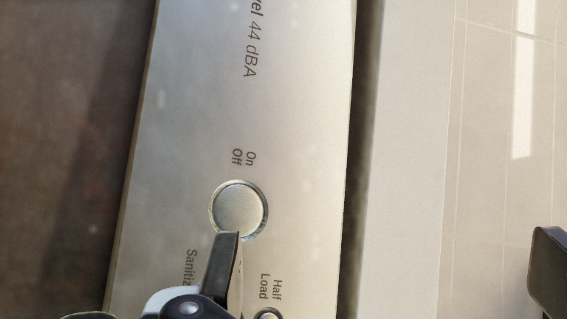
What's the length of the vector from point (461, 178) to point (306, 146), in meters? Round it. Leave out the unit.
0.79
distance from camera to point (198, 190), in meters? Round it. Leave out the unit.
0.20
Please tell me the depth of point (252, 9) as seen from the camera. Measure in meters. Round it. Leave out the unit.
0.22
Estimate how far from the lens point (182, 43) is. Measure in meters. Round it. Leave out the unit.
0.21
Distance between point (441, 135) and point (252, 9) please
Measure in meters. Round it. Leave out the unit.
0.10
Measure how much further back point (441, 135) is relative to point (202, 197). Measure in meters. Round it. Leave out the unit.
0.04
